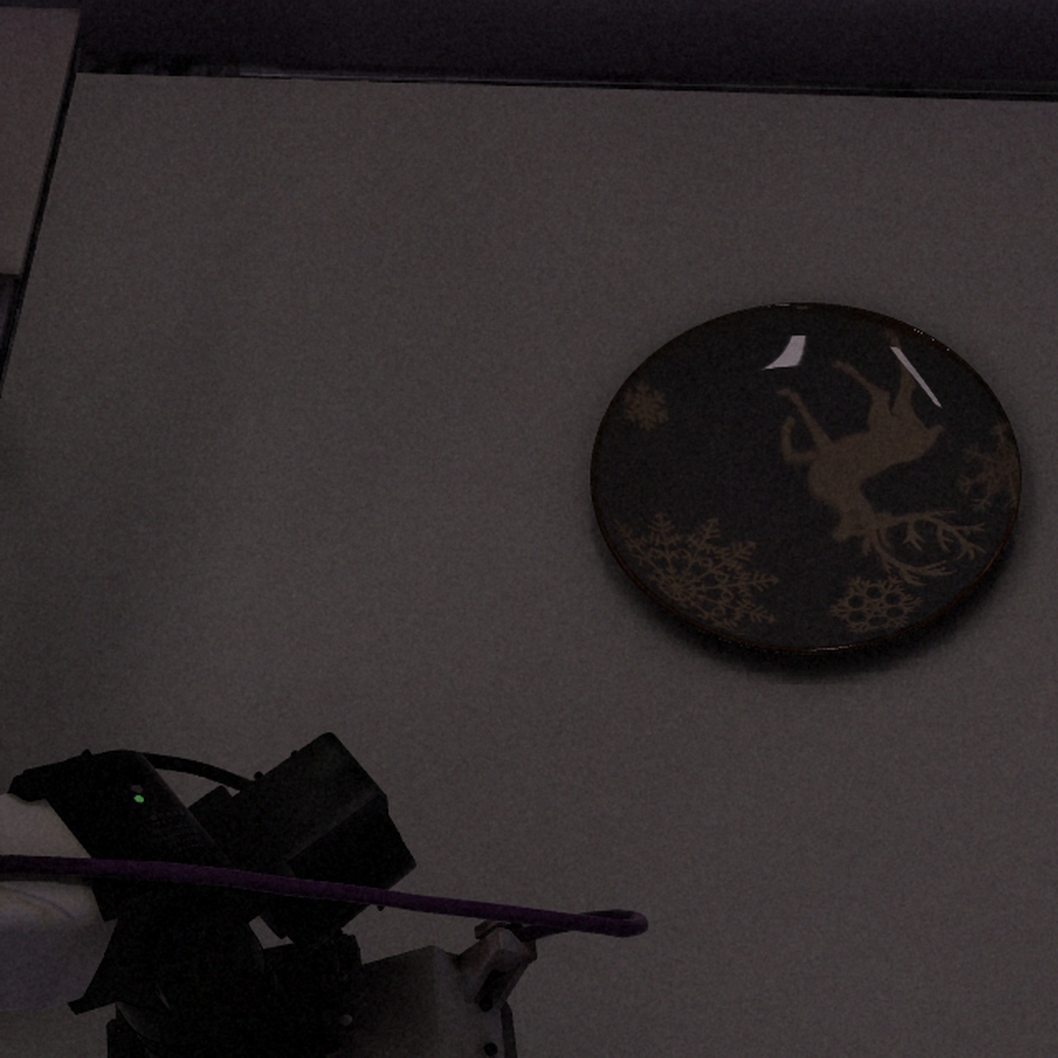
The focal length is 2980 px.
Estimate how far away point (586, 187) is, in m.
1.625
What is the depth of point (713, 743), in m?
1.427
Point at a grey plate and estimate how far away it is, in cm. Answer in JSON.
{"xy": [860, 500], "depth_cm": 150.3}
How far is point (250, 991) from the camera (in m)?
1.127
